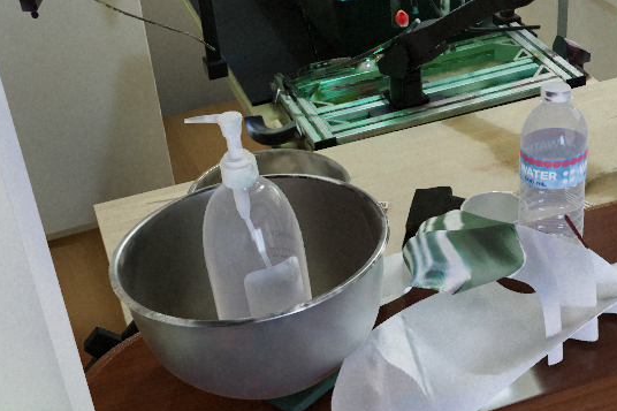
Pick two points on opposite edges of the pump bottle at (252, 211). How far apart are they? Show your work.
True span ~ 7.6 cm
Endpoints: (203, 220), (291, 205)
Apparent span = sqrt((291 - 203)**2 + (220 - 205)**2) = 89 px
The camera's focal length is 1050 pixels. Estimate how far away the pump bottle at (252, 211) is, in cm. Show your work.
Distance from the camera = focal length * true span / apparent span = 1050 * 7.6 / 89 = 89.7 cm
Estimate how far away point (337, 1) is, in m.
1.954
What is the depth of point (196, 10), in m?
2.346
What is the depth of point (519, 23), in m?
2.102
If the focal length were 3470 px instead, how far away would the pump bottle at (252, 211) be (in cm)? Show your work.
Distance from the camera = focal length * true span / apparent span = 3470 * 7.6 / 89 = 296.3 cm
